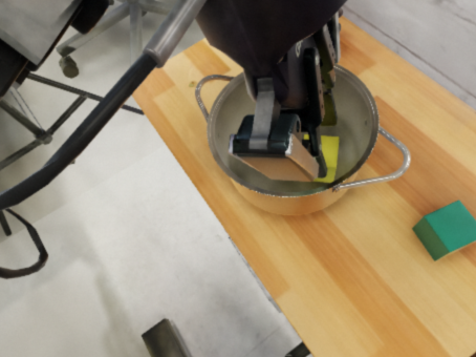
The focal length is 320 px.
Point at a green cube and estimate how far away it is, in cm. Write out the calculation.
Pixel: (445, 235)
Endpoints: (438, 209), (458, 249)
Size in the image = sqrt((458 - 438)**2 + (249 - 209)**2) = 45 px
Physical size ~ 3.0 cm
Depth = focal length * physical size / size in the image = 320 * 3.0 / 45 = 21.3 cm
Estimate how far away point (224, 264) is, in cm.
85.1
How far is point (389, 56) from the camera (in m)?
0.335
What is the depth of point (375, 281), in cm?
24.4
